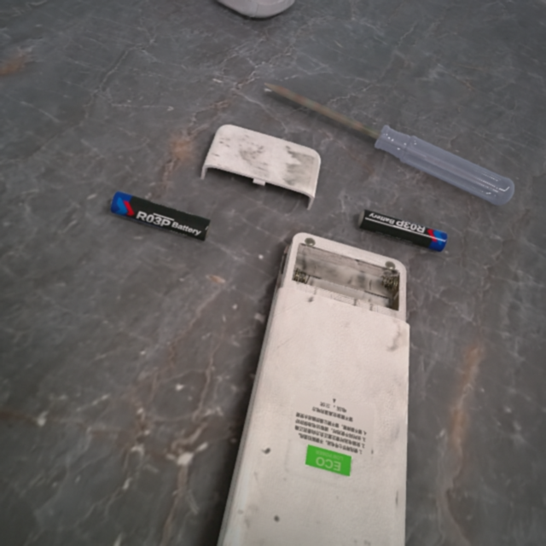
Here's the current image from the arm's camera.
**depth from camera for the screwdriver at column 451, row 163
(Unit: centimeters) Reply in plain English.**
Looks like 29.8 centimetres.

**depth from camera for the white remote control at column 299, row 470
(Unit: centimeters) Reply in plain English.**
Looks like 17.3 centimetres.

**depth from camera for the black battery at column 153, row 214
(Unit: centimeters) Reply in plain English.**
Looks like 23.5 centimetres.

**depth from camera for point column 212, row 20
(Unit: centimeters) Reply in plain English.**
Looks like 36.0 centimetres.

